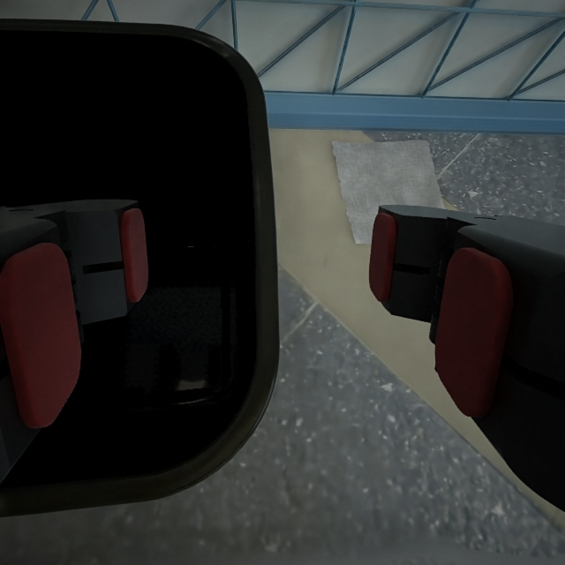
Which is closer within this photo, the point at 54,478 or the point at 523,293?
the point at 523,293

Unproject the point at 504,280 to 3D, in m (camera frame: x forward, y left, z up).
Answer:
(0.067, -0.040, 0.000)

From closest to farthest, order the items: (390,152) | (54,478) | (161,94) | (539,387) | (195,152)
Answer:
(539,387) < (54,478) < (161,94) < (195,152) < (390,152)

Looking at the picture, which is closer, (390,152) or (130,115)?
(130,115)

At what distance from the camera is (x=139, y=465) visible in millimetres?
137

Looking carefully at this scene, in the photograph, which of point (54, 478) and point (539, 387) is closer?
point (539, 387)

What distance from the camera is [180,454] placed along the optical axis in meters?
0.144

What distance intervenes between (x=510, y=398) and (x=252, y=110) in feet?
0.521

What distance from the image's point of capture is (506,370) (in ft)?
0.222

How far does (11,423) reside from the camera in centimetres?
6.3

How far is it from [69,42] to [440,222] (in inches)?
7.93

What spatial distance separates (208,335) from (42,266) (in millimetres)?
304

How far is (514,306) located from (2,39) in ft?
0.820

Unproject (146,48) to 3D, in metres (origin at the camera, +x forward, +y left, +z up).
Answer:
(0.191, 0.071, 0.122)

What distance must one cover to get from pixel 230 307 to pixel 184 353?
0.065 meters

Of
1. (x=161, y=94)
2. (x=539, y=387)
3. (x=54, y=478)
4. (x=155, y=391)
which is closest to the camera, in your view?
(x=539, y=387)

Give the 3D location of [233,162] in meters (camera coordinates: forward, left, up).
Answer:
(0.249, 0.033, 0.081)

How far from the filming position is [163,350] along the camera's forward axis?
362 mm

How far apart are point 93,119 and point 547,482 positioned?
0.901ft

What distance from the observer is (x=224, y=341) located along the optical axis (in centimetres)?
37.0

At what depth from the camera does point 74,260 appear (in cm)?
11.8

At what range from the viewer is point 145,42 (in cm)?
18.8

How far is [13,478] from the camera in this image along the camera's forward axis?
13.4 centimetres
